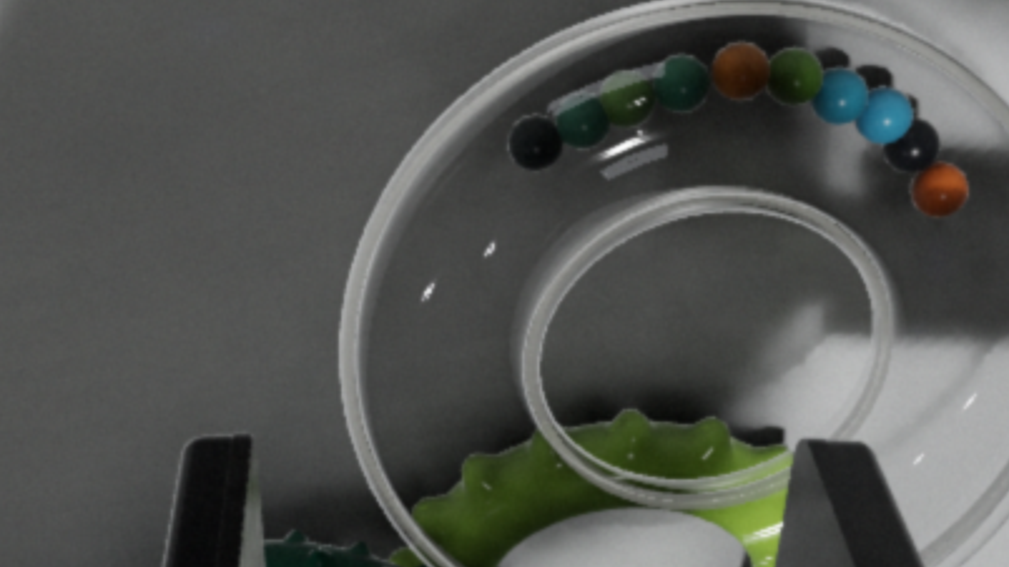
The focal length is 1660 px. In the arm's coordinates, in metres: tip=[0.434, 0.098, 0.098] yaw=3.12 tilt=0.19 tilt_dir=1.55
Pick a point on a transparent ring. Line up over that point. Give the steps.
Transparent ring: pixel (965, 211)
Where the gripper would land: (503, 319)
Offset right in the image ~ 0.047 m
Offset up in the image ~ 0.012 m
Image right, in the arm's axes = (cos(yaw), sin(yaw)) = (cos(3.12), sin(3.12)) = (-1.000, 0.022)
Image up, in the arm's axes = (-sin(yaw), cos(yaw)) = (-0.022, -1.000)
Move = offset right * image right + offset up * image up = 0.047 * (-1.000, 0.022) + 0.012 * (-0.022, -1.000) = (-0.047, -0.011) m
New position = tip + move = (0.434, 0.098) + (-0.047, -0.011) = (0.387, 0.087) m
Distance to move = sqrt((-0.047)**2 + (-0.011)**2) = 0.048 m
Lined up before moving (within 0.02 m)? 0.048 >= 0.02, so no
